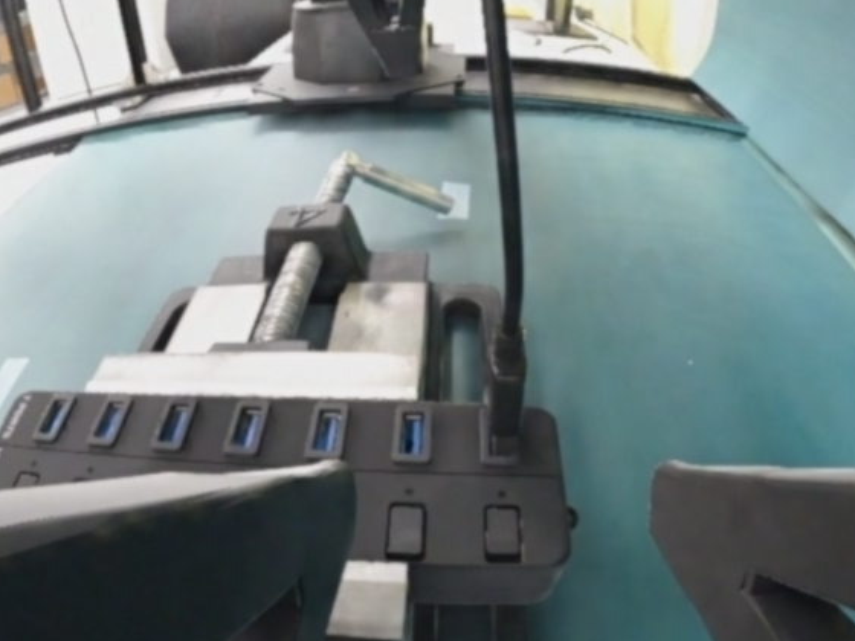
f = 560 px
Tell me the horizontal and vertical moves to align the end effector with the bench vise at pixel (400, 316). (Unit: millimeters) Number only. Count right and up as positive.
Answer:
(-24, 7)
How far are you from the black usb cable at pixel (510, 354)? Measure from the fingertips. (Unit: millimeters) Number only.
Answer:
45
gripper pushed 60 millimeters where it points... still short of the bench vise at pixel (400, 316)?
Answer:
Yep.
